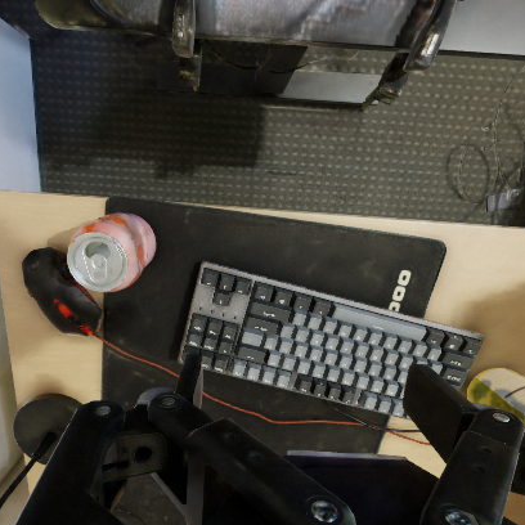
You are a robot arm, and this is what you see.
Projected onto the approach axis, the distance from the fingertips to the spot at x=436, y=362 comes to 266 mm.
The alignment correction needed for the red soda can located at x=117, y=242 in the gripper frame is 133 mm left and 37 mm up.
Compared with the fingertips, the black computer mouse located at x=55, y=285 sits off to the side by 241 mm left.
Depth-wise, along the approach, the black computer mouse located at x=55, y=285 lies in front of the fingers by 255 mm.
The left/right gap between the gripper fingers and the spot at x=88, y=216 measures 207 mm left.
